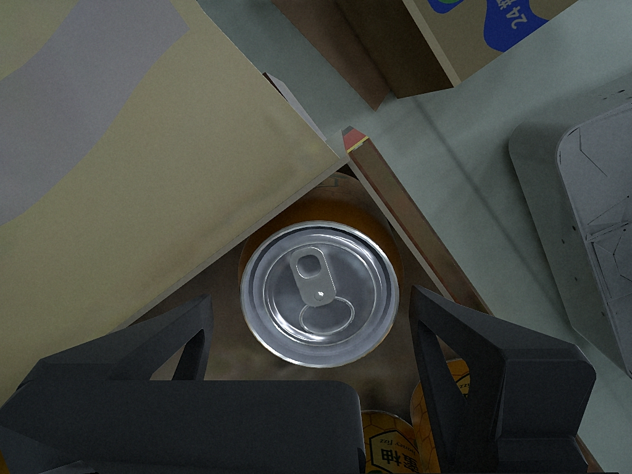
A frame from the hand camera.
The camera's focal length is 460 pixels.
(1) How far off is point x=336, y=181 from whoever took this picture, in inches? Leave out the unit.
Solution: 8.2
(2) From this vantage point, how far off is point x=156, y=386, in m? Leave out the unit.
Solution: 0.093
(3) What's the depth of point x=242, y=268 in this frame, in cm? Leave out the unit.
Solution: 17.3
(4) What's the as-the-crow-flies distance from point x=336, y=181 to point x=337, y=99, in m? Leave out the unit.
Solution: 0.765
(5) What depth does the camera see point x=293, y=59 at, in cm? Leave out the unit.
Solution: 91.0
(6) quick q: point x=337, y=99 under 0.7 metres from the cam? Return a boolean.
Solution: False
